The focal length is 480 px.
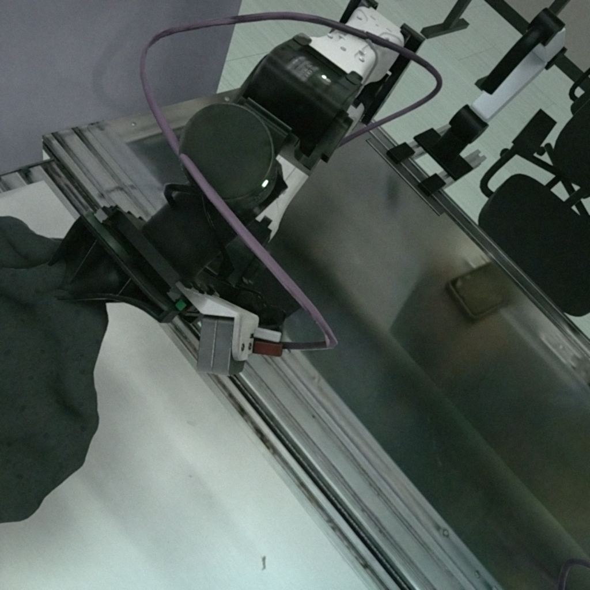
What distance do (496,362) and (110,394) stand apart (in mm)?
581

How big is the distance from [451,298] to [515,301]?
15.1 centimetres

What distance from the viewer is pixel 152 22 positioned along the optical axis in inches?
24.95

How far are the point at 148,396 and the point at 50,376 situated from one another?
182mm

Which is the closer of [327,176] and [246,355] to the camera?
[246,355]

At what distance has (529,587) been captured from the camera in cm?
59.0

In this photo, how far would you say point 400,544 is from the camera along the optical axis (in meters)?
0.558

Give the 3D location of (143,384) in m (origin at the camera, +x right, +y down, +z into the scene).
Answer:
(-0.170, 0.100, 0.537)

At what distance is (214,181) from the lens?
0.286 meters

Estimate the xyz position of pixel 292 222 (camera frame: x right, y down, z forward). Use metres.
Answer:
(-0.004, -0.114, 0.748)

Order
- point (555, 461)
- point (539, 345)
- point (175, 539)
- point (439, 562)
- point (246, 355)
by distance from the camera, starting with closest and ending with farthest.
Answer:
1. point (246, 355)
2. point (175, 539)
3. point (439, 562)
4. point (555, 461)
5. point (539, 345)

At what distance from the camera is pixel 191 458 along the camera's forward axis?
1.695ft

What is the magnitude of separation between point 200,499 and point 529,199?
5.067 feet

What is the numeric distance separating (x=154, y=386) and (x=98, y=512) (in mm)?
136

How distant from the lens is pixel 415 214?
88.0cm

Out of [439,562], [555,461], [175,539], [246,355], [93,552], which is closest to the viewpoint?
[246,355]

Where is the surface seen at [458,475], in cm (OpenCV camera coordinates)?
(21.6, 23.9, 63.2)

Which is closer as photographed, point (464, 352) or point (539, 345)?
point (464, 352)

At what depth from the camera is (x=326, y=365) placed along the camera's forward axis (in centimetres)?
63.9

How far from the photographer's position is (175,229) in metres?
0.353

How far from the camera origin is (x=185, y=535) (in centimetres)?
47.8

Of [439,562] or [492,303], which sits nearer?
[439,562]

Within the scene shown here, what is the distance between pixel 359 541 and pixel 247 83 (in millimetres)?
498
